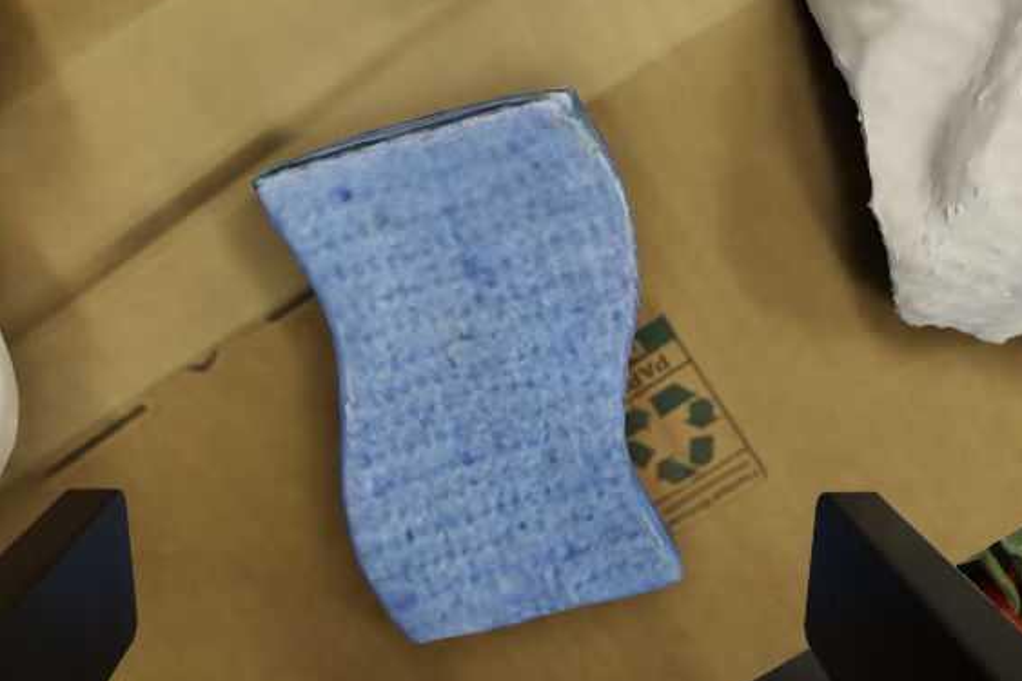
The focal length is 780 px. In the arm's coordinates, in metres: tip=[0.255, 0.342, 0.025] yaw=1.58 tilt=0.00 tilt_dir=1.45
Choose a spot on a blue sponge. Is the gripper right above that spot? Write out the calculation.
Blue sponge: pixel (521, 207)
Where the gripper would land: (465, 374)
Gap right in the image ~ 0.011 m
Gap up in the image ~ 0.036 m
Image right, in the arm's axes = (cos(yaw), sin(yaw)) = (cos(1.58), sin(1.58)) = (-0.009, 1.000)
Image up, in the arm's axes = (-sin(yaw), cos(yaw)) = (-1.000, -0.009)
Move = gap right * image right + gap up * image up = 0.011 * (-0.009, 1.000) + 0.036 * (-1.000, -0.009) = (-0.036, 0.011) m
Target = tip + move = (0.255, 0.342) + (-0.036, 0.011) = (0.219, 0.353) m
Distance to move = sqrt((-0.036)**2 + 0.011**2) = 0.038 m
Lined up (within 0.02 m)? 0.038 >= 0.02, so no
